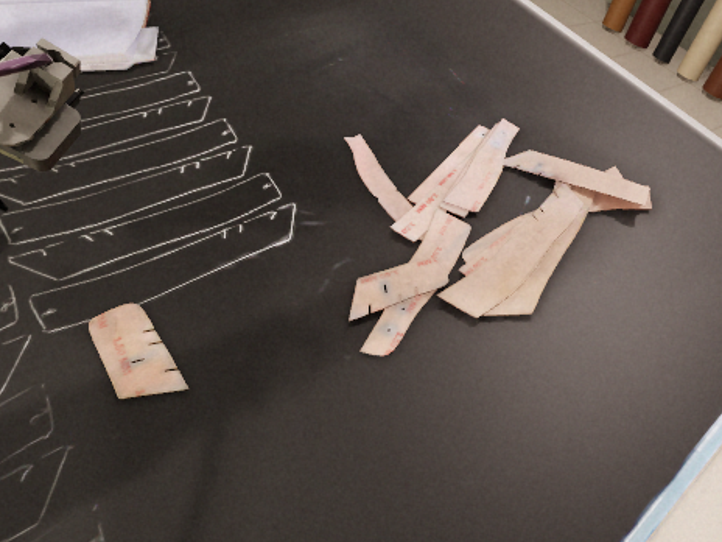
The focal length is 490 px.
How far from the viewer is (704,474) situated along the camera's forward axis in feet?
1.131

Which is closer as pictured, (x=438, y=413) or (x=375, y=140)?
(x=438, y=413)

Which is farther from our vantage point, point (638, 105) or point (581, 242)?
point (638, 105)

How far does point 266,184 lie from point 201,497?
0.333 meters

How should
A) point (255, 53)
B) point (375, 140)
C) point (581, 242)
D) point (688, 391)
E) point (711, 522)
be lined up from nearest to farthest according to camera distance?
point (711, 522)
point (688, 391)
point (581, 242)
point (375, 140)
point (255, 53)

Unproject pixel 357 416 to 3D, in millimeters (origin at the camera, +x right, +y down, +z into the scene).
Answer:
(8, 121, 418)

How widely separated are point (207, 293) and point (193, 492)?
18.0 centimetres

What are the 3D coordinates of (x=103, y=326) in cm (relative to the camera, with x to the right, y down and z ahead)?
(-19.5, 4.9, 49.7)

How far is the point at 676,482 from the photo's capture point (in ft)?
1.126

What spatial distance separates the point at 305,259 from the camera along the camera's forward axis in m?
0.531

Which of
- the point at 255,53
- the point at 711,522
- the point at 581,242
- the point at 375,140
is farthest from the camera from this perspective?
the point at 255,53

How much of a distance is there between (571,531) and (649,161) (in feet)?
1.659

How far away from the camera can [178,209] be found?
58.7 cm

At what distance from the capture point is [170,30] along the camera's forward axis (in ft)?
2.703

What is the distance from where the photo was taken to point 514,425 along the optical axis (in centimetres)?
39.4

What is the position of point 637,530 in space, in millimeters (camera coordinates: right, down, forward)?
(216, 203, 327)

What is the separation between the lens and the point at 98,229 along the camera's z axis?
57.4cm

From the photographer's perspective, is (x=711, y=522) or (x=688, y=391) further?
(x=688, y=391)

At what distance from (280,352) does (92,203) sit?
26.9 centimetres

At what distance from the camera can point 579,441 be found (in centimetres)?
37.7

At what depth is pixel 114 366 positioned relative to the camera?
1.541 ft

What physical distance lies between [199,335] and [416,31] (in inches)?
24.12

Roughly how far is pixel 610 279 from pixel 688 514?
0.243 meters
